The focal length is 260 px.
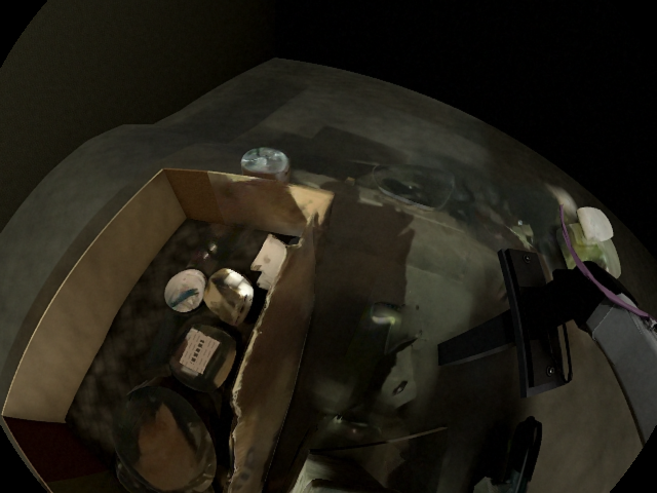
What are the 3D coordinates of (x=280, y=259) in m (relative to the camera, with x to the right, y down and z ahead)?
(-0.089, 0.024, 0.476)

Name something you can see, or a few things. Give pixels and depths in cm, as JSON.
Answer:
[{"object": "white round tin", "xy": [184, 285], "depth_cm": 45.8}, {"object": "large rounded container", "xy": [148, 444], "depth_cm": 23.1}, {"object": "shiny rounded package", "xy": [235, 296], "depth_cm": 42.7}]

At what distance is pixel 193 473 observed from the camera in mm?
225

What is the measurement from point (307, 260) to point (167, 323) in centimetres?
31.5

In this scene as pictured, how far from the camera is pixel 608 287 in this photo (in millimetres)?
142

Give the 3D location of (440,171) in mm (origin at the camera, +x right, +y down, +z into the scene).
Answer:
(547, -367, 1136)

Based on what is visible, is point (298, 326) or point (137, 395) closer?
point (137, 395)

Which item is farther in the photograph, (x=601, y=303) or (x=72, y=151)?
(x=72, y=151)

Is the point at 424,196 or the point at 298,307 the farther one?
the point at 424,196

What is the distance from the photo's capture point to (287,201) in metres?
0.468

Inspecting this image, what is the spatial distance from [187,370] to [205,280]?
184mm

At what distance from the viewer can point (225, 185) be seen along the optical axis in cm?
44.6

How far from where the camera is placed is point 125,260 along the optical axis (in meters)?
0.403

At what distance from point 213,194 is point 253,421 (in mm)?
417

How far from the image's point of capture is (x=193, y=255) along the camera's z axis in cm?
50.3

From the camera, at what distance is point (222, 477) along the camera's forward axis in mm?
284

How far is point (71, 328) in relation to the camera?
287 millimetres

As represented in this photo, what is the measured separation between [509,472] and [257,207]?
0.769m
